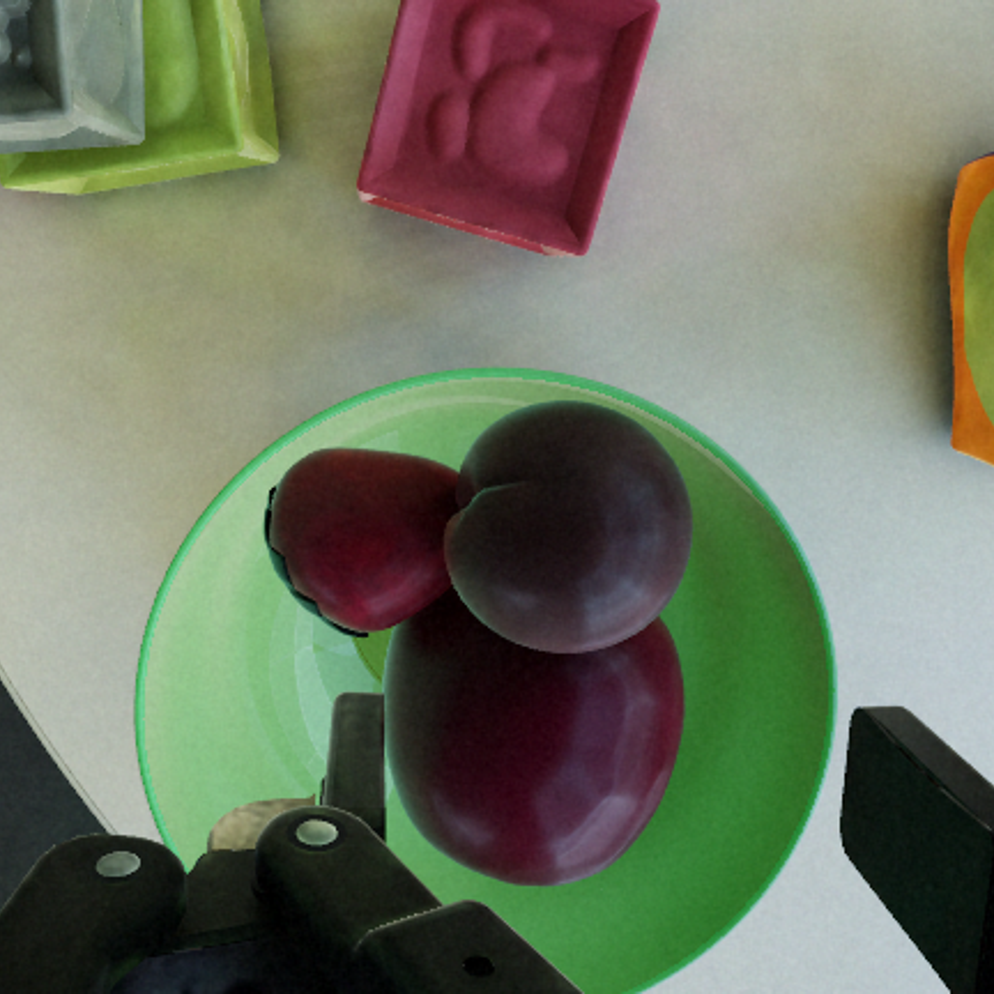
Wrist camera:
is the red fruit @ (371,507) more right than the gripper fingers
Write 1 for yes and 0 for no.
0
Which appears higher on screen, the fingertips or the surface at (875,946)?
the fingertips
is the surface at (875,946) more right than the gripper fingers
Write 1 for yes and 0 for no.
1
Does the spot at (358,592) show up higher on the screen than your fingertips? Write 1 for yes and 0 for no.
1
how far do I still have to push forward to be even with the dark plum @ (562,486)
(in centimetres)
6.7
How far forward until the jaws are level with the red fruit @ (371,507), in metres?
0.101
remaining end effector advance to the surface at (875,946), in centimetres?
16.4
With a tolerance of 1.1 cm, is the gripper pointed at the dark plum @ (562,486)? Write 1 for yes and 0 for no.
0
